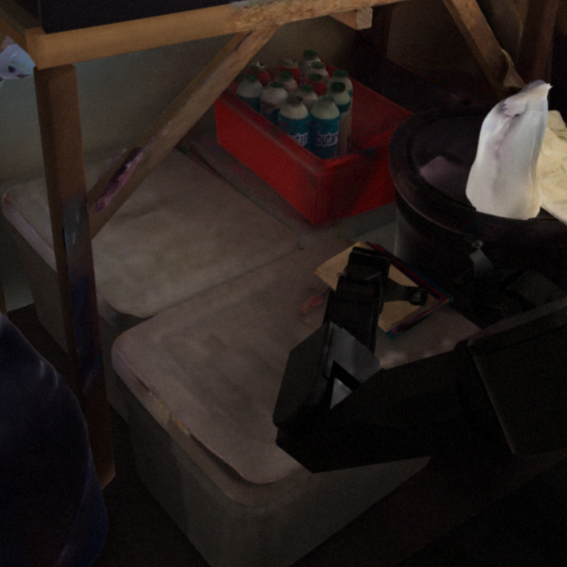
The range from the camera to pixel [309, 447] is 1.0 meters.
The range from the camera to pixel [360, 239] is 1.8 meters.
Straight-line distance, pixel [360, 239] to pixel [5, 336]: 0.8 meters.
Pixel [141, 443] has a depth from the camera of 1.5 meters.
